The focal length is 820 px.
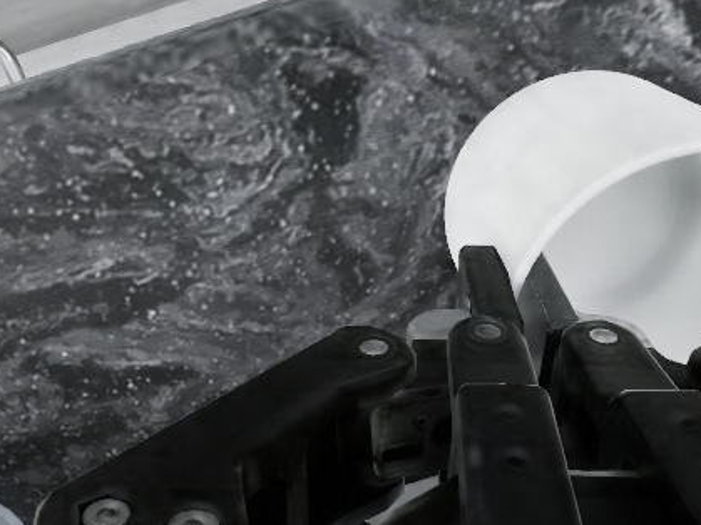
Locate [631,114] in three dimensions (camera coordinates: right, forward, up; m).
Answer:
(0.058, 0.168, 0.031)

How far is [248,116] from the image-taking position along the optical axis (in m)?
0.280

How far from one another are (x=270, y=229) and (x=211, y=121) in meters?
0.044

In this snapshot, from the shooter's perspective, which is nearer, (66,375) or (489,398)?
(489,398)

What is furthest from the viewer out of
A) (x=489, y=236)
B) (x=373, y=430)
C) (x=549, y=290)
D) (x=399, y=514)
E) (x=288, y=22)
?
(x=288, y=22)

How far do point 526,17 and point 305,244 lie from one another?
0.110 meters

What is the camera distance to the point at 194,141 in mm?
283

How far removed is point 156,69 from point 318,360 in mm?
185

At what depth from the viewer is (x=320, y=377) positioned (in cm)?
11.4

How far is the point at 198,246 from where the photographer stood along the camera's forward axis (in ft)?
0.976

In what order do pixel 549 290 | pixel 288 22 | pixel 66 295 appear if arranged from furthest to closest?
1. pixel 66 295
2. pixel 288 22
3. pixel 549 290

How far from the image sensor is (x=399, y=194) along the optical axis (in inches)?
11.52

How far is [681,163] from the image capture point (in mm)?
230

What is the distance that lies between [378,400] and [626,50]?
20.5 centimetres

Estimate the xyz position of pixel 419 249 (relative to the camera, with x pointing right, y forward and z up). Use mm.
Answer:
(25, 301, 5)

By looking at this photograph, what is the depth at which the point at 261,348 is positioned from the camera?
314mm

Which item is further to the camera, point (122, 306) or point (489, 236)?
point (122, 306)

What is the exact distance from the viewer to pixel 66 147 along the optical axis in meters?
0.283

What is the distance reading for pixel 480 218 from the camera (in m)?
0.185

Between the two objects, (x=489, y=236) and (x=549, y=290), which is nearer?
(x=549, y=290)

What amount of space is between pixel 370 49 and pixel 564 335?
170 millimetres

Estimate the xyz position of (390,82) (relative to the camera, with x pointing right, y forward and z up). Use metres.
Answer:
(0.014, 0.278, 0.061)

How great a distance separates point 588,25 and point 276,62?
0.345 ft
